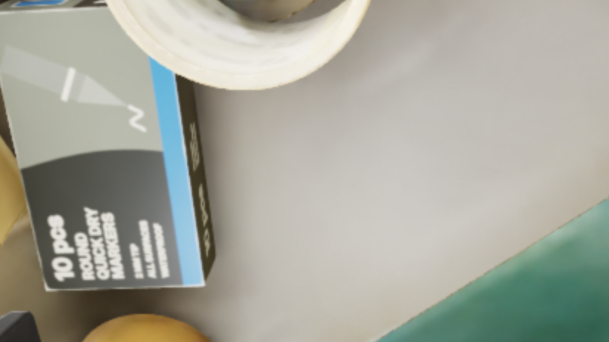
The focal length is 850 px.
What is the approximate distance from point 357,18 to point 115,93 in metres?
0.153

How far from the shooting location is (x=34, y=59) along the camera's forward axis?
14.69 inches

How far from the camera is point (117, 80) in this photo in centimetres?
37.3

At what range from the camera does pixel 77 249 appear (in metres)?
0.409

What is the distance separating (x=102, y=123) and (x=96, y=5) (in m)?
0.052

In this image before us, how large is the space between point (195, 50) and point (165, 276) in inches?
6.27

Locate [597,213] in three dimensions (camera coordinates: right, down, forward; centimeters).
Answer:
(43.1, 6.2, 123.8)

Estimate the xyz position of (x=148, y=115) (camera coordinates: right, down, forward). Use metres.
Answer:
(-0.068, -0.024, 0.379)

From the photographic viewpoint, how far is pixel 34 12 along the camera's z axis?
0.365 m

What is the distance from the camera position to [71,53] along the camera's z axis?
1.215 feet

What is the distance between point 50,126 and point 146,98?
4.6cm

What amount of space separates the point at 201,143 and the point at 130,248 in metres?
0.059

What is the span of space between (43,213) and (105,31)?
0.309ft

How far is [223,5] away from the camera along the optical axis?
1.097 feet

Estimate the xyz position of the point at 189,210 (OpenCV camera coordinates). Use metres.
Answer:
(-0.052, 0.018, 0.395)

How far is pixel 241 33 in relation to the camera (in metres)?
0.315

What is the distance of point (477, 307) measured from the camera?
1.320 m

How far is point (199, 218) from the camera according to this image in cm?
40.5
